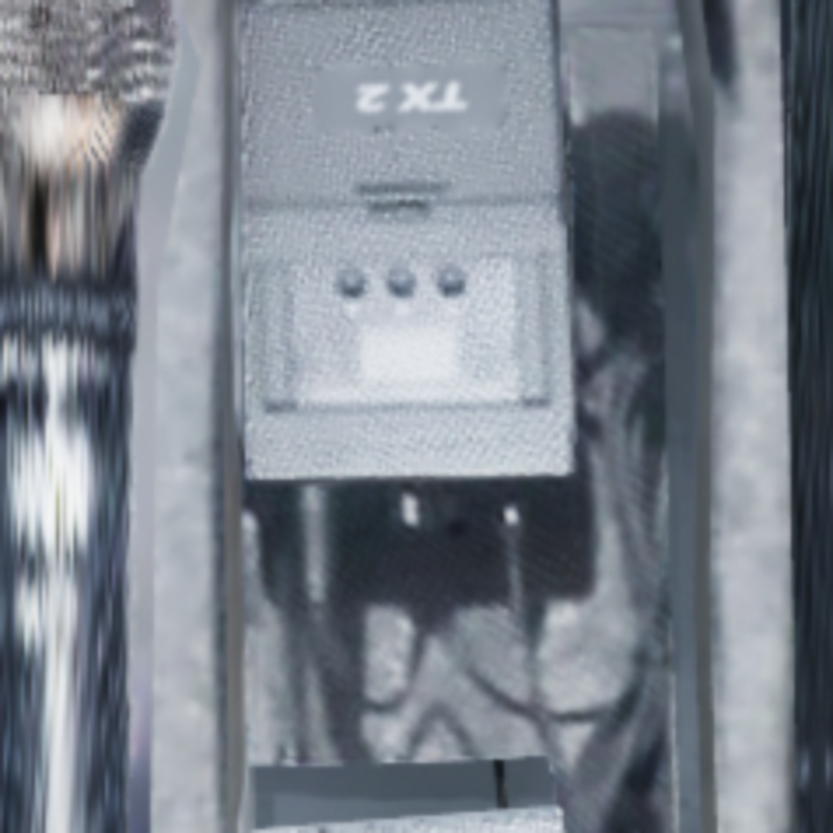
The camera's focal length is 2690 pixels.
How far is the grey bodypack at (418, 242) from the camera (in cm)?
49.4
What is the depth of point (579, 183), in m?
0.511
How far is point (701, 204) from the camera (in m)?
0.508
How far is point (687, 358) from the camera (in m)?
0.517
